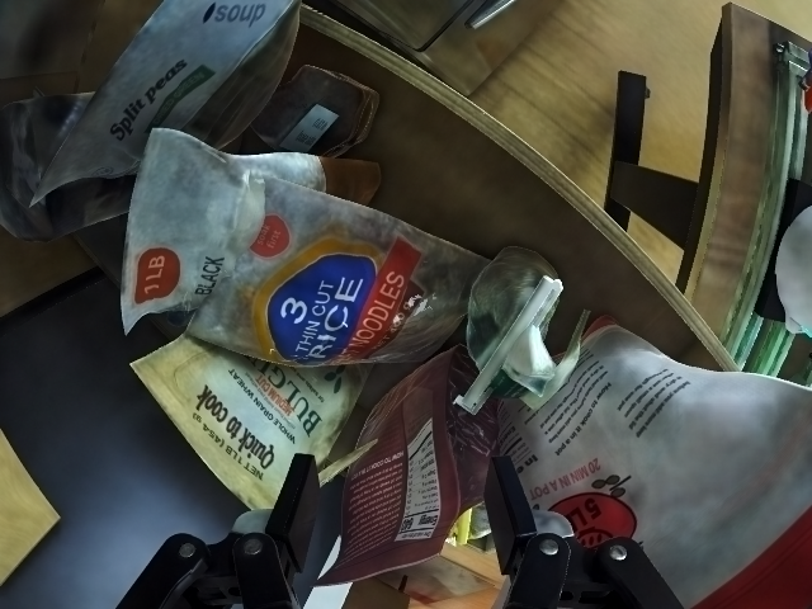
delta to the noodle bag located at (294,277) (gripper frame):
6.9 cm to the left, 4.1 cm up, 12.1 cm forward.
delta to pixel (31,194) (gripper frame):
23.6 cm to the left, 11.7 cm up, 5.7 cm forward.
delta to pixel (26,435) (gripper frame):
32.1 cm to the left, 6.8 cm down, 4.1 cm forward.
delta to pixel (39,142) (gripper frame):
21.2 cm to the left, 14.5 cm up, 4.9 cm forward.
